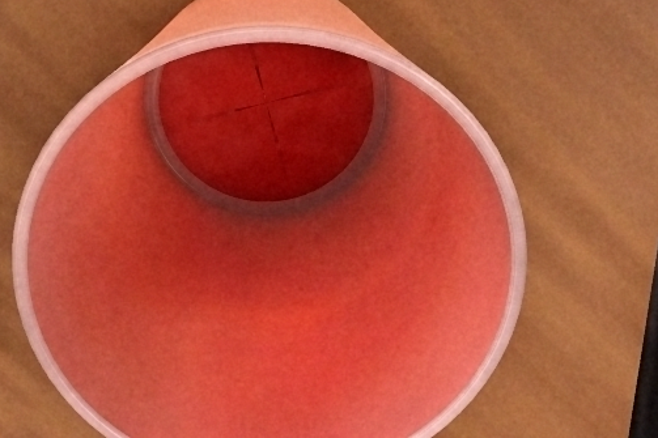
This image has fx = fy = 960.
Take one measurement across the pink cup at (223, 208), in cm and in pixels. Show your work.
Physical size ≈ 4.0 cm
Opposite edges: (18, 208), (520, 208)
Size in pixels = 520 - 18 = 502 px
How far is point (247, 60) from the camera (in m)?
0.12
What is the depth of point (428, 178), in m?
0.11
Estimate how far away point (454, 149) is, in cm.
9.5
